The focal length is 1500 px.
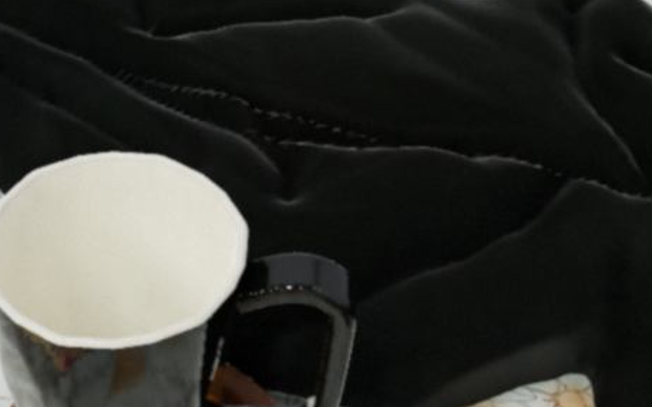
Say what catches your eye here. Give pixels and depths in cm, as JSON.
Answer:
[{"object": "mug", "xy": [81, 248], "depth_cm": 51.4}]

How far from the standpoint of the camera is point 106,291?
52.8 cm

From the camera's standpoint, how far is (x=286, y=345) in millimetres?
562

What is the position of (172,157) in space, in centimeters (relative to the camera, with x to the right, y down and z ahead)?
(-6.3, -1.9, 61.5)

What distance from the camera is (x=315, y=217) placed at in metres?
0.578

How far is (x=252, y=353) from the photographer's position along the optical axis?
564 mm

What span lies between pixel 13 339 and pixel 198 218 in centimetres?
7.9

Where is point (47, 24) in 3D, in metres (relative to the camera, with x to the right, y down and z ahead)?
(-0.124, -0.080, 0.668)

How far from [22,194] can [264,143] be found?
0.157m

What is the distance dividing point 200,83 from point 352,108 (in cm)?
6.7

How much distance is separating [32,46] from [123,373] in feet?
0.820

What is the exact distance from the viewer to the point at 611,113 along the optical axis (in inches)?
24.95

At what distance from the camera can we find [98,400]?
45.5 centimetres

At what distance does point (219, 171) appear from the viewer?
597 millimetres

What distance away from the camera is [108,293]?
0.529 metres
